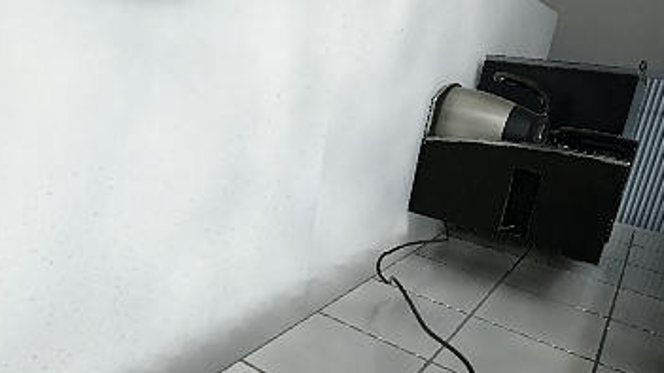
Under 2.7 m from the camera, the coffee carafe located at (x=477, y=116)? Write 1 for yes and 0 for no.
1
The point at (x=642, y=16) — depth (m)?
1.798 m
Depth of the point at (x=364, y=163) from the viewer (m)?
0.895 m
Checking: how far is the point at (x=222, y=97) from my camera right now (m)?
0.554 m
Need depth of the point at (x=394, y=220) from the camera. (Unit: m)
1.083 m
